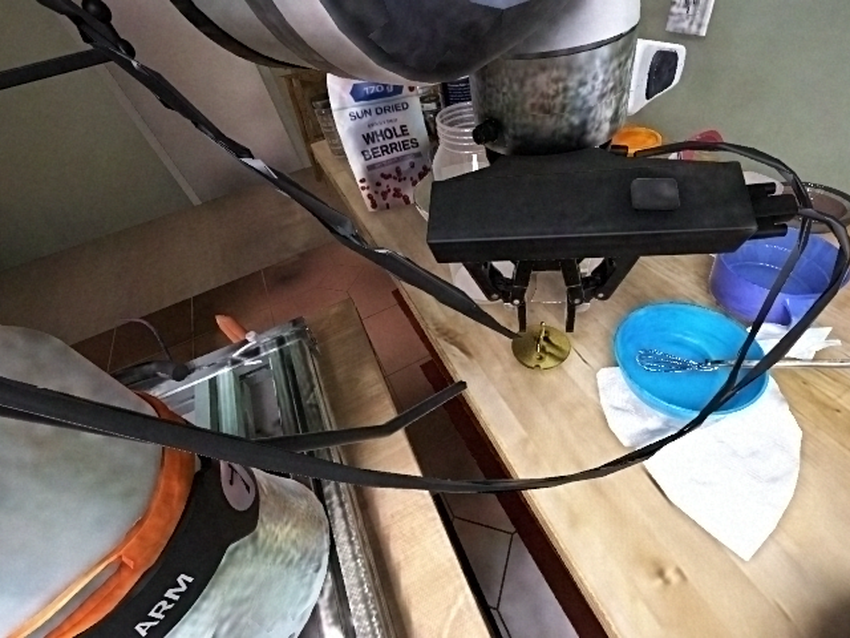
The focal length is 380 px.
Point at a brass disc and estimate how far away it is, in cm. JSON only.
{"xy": [538, 351], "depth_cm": 38.2}
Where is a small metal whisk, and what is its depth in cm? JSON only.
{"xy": [805, 363], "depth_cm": 28.5}
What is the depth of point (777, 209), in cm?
16.5
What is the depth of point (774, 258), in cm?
41.9
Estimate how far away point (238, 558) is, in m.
0.21
